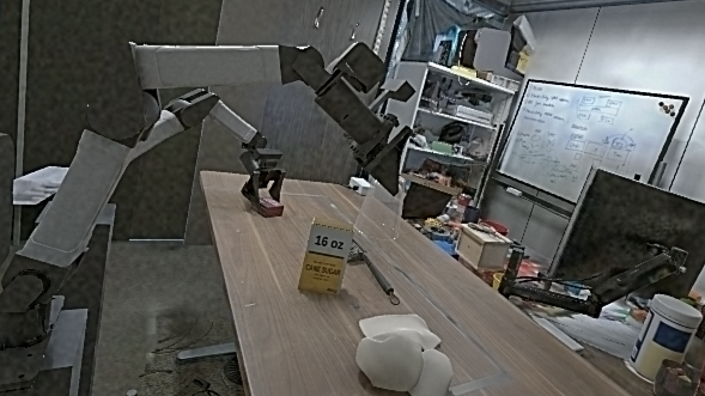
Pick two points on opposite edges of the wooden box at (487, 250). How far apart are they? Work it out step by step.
Physical span ~ 18.3 cm
Edges: (457, 243), (507, 255)
Span in pixels = sqrt((507 - 457)**2 + (255 - 243)**2) = 51 px
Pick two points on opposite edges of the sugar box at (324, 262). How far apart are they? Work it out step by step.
Physical span ~ 17.4 cm
Edges: (318, 292), (334, 220)
Span in pixels = sqrt((334 - 318)**2 + (292 - 220)**2) = 74 px
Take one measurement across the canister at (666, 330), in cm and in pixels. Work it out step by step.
Physical span ~ 22.6 cm
Edges: (646, 377), (680, 301)
Span in pixels = sqrt((680 - 646)**2 + (377 - 301)**2) = 83 px
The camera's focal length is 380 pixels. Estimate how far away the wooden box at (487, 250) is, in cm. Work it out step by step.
Distance = focal length * physical span / span in pixels = 380 * 18.3 / 51 = 136.4 cm
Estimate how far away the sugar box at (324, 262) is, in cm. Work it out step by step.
Distance = focal length * physical span / span in pixels = 380 * 17.4 / 74 = 89.4 cm
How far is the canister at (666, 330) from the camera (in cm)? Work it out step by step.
Distance = focal length * physical span / span in pixels = 380 * 22.6 / 83 = 103.5 cm
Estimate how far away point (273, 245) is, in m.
1.05
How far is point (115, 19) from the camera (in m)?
2.13
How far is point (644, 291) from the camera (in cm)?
128.7
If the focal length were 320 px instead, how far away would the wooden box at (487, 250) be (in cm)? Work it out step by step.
Distance = focal length * physical span / span in pixels = 320 * 18.3 / 51 = 114.8 cm
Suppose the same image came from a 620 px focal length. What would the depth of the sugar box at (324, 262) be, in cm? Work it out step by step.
Distance = focal length * physical span / span in pixels = 620 * 17.4 / 74 = 145.8 cm
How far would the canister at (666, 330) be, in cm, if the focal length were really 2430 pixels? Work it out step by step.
Distance = focal length * physical span / span in pixels = 2430 * 22.6 / 83 = 661.7 cm
